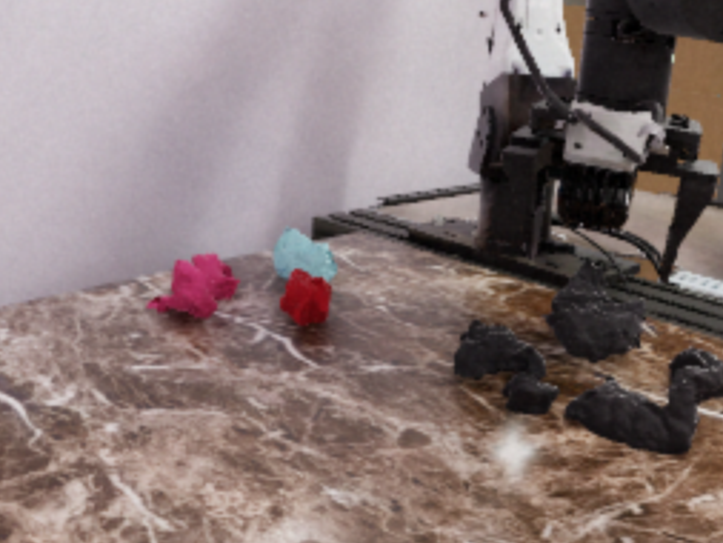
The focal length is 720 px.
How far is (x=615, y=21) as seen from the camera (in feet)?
1.247

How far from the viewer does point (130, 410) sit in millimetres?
338

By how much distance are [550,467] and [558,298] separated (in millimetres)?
184

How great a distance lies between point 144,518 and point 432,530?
109mm

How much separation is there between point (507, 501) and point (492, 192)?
1.130ft

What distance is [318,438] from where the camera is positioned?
0.321m

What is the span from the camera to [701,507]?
10.33 inches

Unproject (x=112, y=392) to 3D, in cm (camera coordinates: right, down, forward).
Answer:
(-12.8, 6.1, 35.4)

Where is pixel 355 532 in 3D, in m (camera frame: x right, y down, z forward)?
(-0.004, 0.096, 0.256)

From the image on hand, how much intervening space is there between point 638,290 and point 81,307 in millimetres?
414

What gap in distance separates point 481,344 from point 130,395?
0.190m

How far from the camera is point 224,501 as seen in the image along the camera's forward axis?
27.2 centimetres

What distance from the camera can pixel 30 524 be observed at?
247 millimetres

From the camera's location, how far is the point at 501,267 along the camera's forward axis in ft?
1.900

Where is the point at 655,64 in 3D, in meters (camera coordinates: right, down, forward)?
(0.164, -0.119, 0.375)

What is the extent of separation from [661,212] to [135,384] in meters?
0.684

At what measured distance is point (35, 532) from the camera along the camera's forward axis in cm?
24.2

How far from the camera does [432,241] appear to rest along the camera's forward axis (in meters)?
0.636
